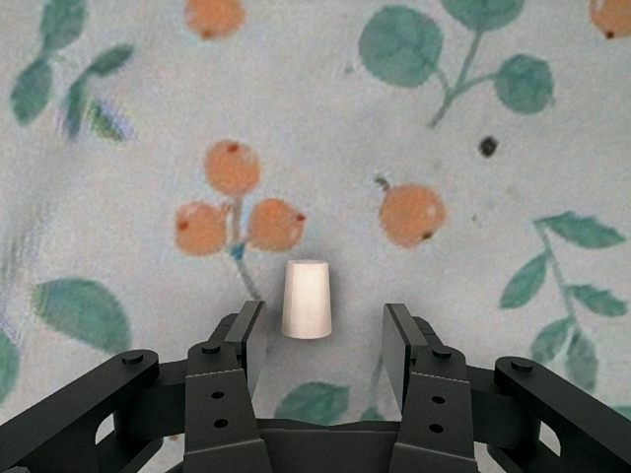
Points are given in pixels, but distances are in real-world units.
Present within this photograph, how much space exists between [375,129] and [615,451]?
12.1cm

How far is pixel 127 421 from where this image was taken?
0.101 m

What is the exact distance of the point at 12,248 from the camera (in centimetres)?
16.8

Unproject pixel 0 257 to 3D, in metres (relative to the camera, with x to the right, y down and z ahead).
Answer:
(-0.128, 0.009, 0.170)

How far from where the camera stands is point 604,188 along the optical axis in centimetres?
16.4

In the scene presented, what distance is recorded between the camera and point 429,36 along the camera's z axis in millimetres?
159

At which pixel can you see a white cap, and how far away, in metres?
(311, 286), 0.152 metres

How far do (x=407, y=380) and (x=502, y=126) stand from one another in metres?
0.105

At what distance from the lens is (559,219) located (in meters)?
0.166

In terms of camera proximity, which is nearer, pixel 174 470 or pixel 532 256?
pixel 174 470

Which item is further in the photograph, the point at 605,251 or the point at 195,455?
the point at 605,251

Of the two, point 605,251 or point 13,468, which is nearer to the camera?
point 13,468

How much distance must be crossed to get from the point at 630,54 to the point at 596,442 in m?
0.150

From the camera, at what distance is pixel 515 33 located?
159 millimetres

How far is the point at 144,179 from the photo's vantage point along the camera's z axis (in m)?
0.164

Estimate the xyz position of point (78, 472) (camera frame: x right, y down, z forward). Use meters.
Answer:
(-0.047, 0.047, 0.082)

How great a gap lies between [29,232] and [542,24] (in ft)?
0.709

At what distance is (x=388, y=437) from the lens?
3.10 inches
